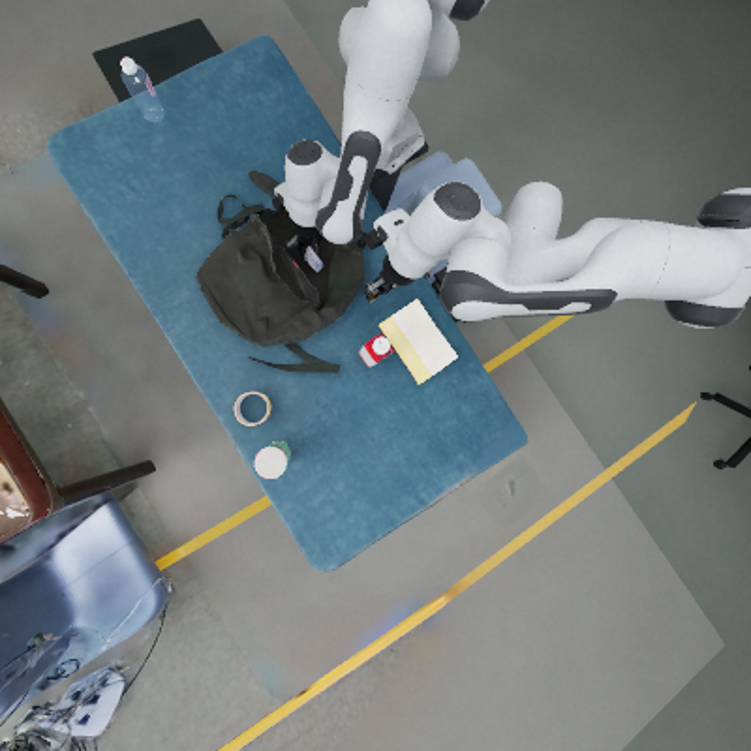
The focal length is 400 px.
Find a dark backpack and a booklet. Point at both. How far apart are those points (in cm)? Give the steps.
Dark backpack: at (271, 293), depth ~ 108.2 cm
Booklet: at (415, 327), depth ~ 115.2 cm
Difference across the image ~ 41.2 cm
Depth difference = 115.2 - 108.2 = 7.0 cm
Distance = sqrt(difference across the image**2 + depth difference**2) = sqrt(41.2**2 + 7.0**2) = 41.8 cm
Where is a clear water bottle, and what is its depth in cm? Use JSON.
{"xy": [143, 83], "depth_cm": 97.5}
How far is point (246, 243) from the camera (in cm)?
107.9
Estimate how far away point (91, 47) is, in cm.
186.7
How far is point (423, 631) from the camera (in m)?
1.851
